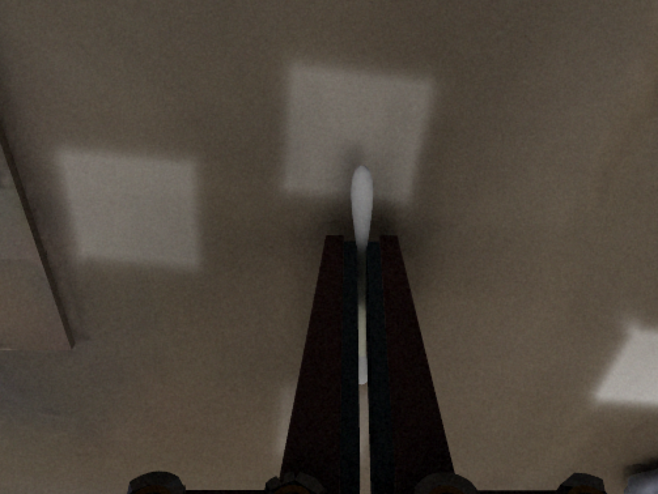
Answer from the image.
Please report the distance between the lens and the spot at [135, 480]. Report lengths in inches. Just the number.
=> 3.0
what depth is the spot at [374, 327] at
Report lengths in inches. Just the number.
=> 4.2
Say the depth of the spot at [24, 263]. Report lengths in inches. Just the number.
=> 5.8
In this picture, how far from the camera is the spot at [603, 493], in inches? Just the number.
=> 2.9
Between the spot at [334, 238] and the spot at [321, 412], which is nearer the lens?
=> spot at [321, 412]
